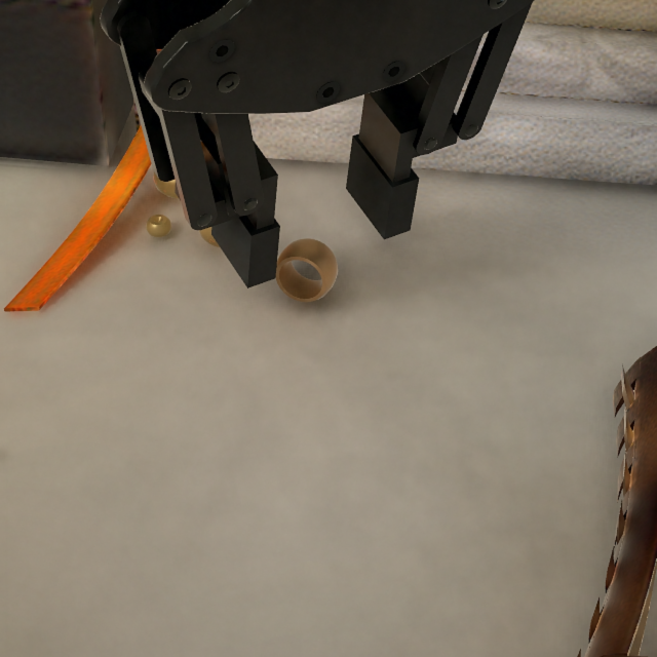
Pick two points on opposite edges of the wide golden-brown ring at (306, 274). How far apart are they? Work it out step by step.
Actual size ≈ 1.4 cm
Edges: (306, 238), (306, 301)
Size in pixels = 301 - 238 = 63 px
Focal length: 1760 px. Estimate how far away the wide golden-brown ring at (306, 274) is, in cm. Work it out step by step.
Distance from the camera = focal length × actual size / size in pixels = 1760 × 1.4 / 63 = 39.1 cm
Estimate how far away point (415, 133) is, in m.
0.38
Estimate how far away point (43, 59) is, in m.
0.42
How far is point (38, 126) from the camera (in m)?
0.44
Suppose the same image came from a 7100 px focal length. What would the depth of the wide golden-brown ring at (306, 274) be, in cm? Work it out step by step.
Distance from the camera = focal length × actual size / size in pixels = 7100 × 1.4 / 63 = 157.8 cm
